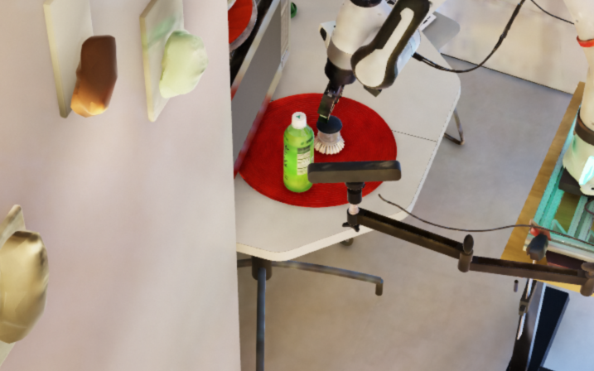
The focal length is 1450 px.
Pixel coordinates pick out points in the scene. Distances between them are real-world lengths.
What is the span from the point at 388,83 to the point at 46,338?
39.96 inches

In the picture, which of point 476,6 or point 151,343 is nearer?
point 151,343

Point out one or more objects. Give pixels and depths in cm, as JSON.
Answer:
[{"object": "dish scrub brush", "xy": [327, 134], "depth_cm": 327.7}]

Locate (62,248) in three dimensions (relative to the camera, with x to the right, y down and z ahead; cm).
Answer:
(-35.7, 9.7, 221.4)

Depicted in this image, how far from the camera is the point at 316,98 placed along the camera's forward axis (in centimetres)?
345.4

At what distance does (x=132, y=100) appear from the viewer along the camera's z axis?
91.77 inches

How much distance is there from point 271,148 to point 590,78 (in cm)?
77.4

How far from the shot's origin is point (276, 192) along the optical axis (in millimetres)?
3235

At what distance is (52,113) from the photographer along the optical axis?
2.051 meters

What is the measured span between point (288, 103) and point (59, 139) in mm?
1386

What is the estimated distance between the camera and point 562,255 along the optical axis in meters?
2.961

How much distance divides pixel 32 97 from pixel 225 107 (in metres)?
0.865

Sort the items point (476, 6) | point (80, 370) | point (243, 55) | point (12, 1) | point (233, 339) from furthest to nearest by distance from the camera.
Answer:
point (476, 6) > point (233, 339) > point (243, 55) > point (80, 370) > point (12, 1)

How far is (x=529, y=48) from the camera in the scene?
14.779ft

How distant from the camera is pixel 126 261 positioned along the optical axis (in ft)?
8.201

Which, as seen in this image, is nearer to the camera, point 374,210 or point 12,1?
point 12,1

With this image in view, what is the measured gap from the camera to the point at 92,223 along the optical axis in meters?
2.304

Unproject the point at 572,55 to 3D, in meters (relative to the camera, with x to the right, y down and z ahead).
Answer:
(0.843, -0.400, 4.447)
